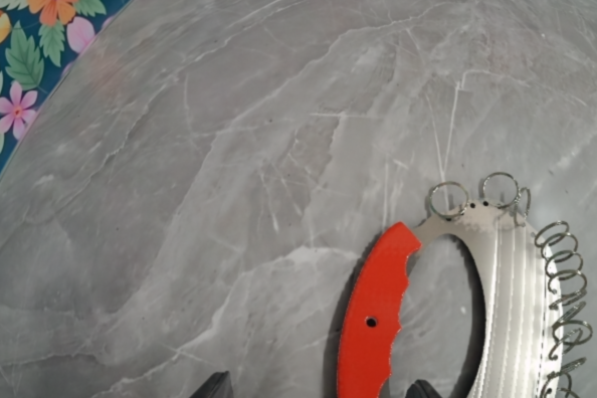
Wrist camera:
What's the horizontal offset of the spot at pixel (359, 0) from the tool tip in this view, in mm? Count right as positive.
32
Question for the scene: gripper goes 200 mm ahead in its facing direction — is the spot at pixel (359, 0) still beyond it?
Yes.
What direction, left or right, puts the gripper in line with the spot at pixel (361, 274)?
right
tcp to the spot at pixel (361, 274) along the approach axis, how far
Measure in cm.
8.8
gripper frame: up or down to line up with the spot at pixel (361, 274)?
down
